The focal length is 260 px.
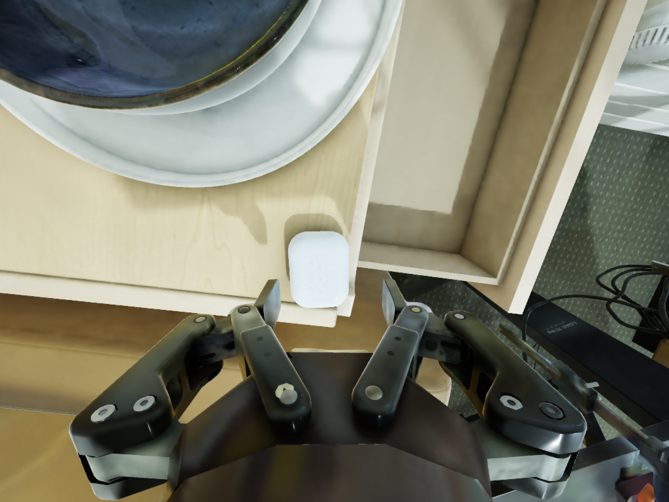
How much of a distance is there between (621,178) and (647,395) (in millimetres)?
930

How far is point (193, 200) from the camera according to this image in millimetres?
189

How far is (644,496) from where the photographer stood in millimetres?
268

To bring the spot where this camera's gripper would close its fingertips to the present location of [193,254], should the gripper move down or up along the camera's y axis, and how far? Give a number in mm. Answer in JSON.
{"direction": "up", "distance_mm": 22}

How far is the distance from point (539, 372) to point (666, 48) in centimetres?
128.2

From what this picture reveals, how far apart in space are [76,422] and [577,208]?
4.336ft

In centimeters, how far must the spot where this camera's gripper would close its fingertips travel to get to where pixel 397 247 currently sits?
22.9

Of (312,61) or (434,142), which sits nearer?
(312,61)

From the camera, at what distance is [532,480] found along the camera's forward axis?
0.073 m

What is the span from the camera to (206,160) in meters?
0.174

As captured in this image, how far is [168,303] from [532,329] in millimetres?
672

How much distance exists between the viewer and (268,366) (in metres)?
0.083

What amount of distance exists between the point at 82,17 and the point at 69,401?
35.8 centimetres

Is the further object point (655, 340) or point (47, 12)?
point (655, 340)

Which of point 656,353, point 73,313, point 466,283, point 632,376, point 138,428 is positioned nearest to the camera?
point 138,428

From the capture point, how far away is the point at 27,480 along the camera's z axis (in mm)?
362

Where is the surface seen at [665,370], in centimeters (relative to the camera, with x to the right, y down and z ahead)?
(49.0, 17.6, 38.3)

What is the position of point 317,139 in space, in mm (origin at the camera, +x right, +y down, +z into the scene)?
(-11, -69, 161)

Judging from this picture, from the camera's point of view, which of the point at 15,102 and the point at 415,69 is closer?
the point at 15,102

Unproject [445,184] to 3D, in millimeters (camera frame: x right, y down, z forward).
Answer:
(157, -94, 365)

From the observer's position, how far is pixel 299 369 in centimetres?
8.8

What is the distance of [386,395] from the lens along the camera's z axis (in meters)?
0.072

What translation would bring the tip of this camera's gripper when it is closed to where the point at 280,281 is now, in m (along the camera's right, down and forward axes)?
(-0.042, -0.001, 0.034)

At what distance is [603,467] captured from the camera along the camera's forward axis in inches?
11.04

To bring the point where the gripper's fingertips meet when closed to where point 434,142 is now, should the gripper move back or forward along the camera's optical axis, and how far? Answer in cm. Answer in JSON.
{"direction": "forward", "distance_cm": 17.2}

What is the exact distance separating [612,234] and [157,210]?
1.431 metres

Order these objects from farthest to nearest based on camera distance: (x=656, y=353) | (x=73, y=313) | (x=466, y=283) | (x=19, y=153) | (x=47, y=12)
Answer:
(x=656, y=353) → (x=466, y=283) → (x=73, y=313) → (x=19, y=153) → (x=47, y=12)
